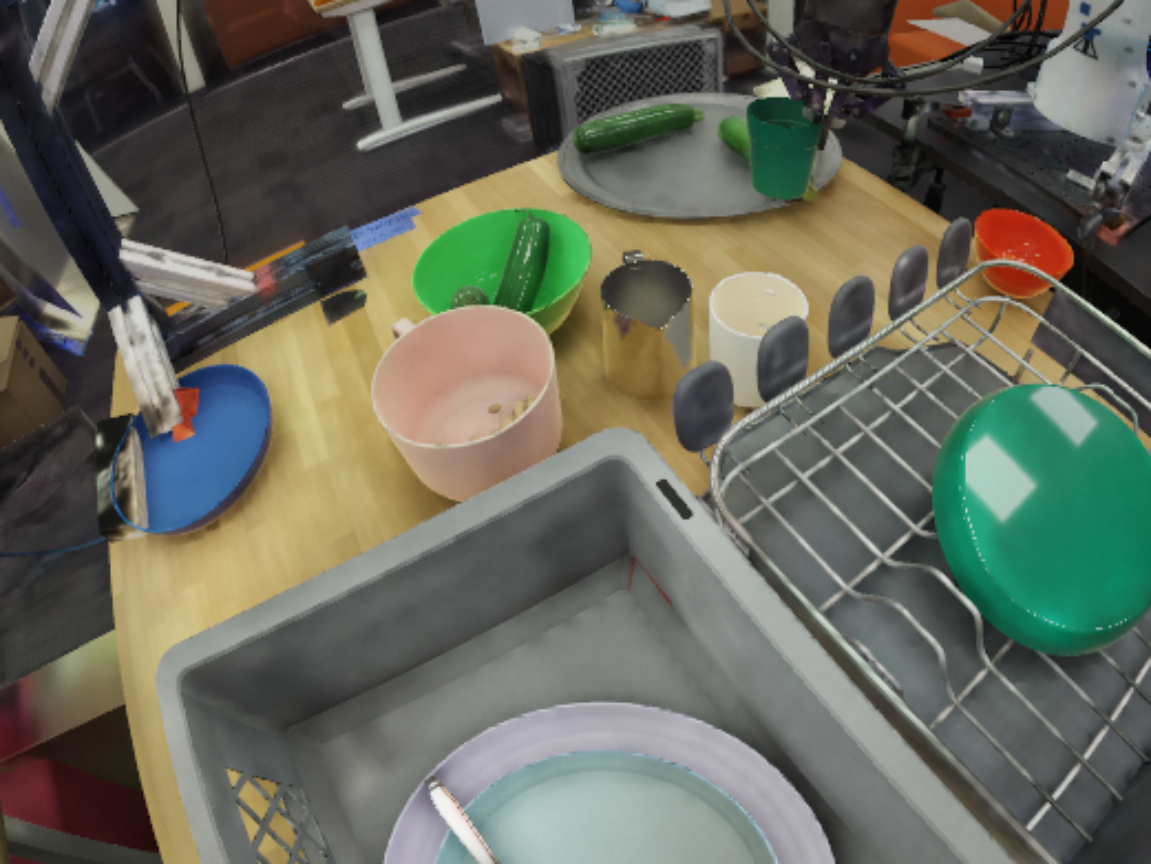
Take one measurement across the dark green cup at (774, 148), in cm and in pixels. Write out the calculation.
Real size ≈ 6.4 cm
Edges: (748, 148), (817, 148)
Apparent size = 817 - 748 = 69 px
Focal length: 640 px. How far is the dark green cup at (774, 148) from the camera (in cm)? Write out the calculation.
Distance = focal length × real size / apparent size = 640 × 6.4 / 69 = 59.4 cm
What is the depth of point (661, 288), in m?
0.505
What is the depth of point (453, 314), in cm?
44.9
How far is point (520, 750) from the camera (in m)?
0.310
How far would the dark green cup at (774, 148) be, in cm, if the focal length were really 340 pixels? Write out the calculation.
Distance = focal length × real size / apparent size = 340 × 6.4 / 69 = 31.5 cm
